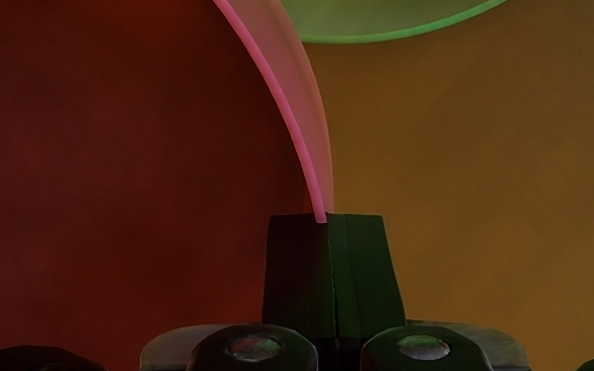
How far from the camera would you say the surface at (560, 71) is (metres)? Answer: 0.290 m
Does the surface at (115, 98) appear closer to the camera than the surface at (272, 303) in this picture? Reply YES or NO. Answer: NO
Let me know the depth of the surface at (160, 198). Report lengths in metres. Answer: 0.225 m
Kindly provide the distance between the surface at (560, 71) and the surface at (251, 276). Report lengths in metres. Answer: 0.094 m
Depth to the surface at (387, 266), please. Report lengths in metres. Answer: 0.157 m
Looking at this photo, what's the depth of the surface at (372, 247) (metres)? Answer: 0.162 m
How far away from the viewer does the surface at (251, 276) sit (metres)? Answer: 0.226 m
